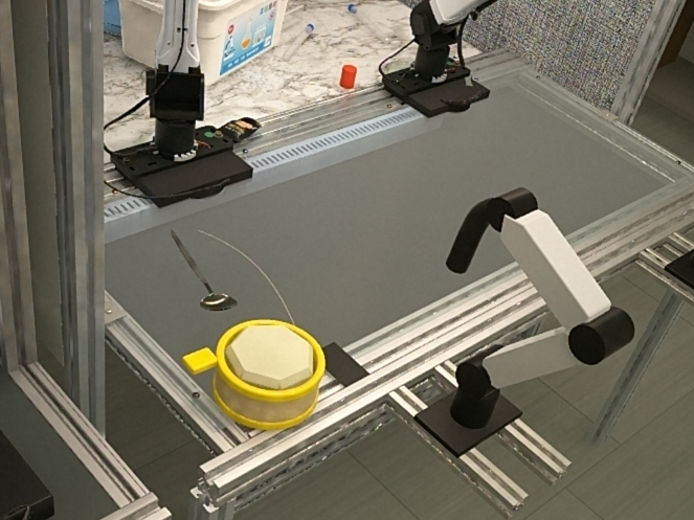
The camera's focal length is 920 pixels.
What distance separates the metal spoon located at 217,304 from the camera? No need to be exact. Answer: 1.3 m.
Planning a pinch grasp: is the round yellow-rimmed container located at 268,397 narrower than the 0.3 m finger gap? Yes or no? Answer: Yes.
Distance from camera: which is greater, the black snack packet located at 248,129 or the round yellow-rimmed container located at 268,397? Answer: The black snack packet.
